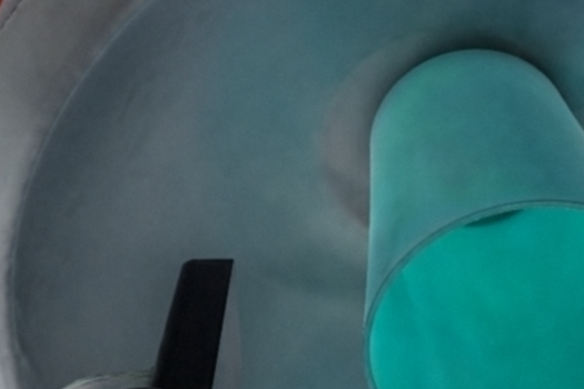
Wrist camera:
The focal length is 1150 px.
The sideways correction needed to align the end effector with the surface at [229, 198] is 4.8 centimetres left.
Ignoring sideways offset, the surface at [514, 306] is ahead of the fingertips along the tool axis by 3.2 centimetres.
The gripper's remaining advance to be level with the surface at [229, 198] is 5.0 centimetres.
